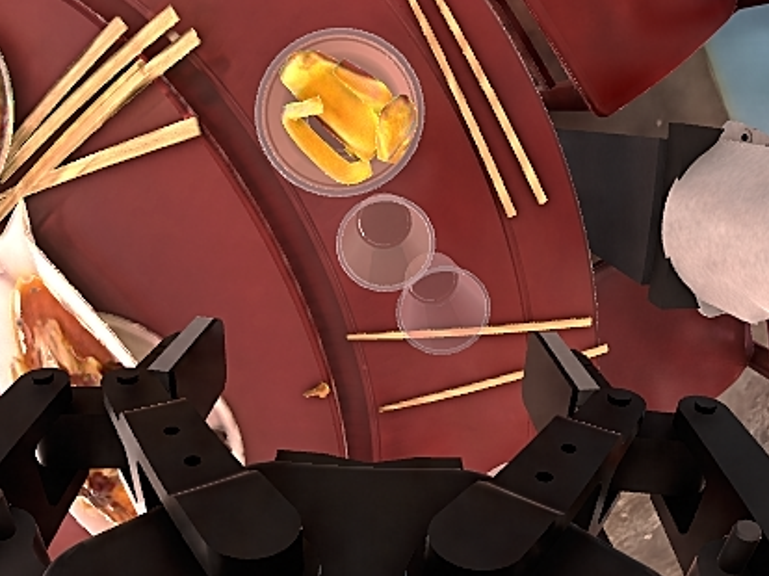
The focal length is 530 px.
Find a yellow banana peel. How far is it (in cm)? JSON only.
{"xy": [389, 129], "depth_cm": 36.2}
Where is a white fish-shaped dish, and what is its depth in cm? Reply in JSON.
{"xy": [17, 242], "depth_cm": 37.7}
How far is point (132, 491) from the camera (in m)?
0.087
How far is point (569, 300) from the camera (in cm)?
46.0
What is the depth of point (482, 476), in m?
0.076
